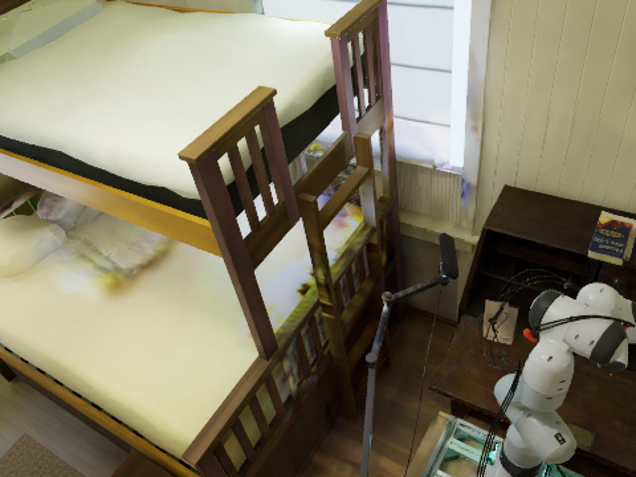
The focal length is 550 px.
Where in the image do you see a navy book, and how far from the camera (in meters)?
[619,235], 1.939 meters

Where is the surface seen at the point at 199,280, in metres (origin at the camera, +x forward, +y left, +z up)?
(2.471, 0.532, -0.187)

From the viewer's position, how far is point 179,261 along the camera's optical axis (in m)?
2.574

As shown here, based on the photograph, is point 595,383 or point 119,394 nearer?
point 595,383

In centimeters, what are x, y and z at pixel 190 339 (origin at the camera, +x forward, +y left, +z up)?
(223.7, 52.0, -41.2)

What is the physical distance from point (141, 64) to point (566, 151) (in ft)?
5.308

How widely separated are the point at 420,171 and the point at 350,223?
404mm

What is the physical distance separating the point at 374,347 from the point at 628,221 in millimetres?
1073

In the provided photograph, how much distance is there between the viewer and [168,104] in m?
1.819

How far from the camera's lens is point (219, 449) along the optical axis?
1.874m

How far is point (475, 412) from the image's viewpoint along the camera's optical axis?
271.9 cm

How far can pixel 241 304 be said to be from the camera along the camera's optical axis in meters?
1.786

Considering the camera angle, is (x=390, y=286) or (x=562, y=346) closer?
(x=562, y=346)

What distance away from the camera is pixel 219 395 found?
6.664ft

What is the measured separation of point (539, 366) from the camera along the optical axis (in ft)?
4.258

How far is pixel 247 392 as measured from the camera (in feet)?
6.241

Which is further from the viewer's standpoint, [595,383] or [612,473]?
[612,473]

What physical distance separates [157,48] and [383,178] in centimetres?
108.5
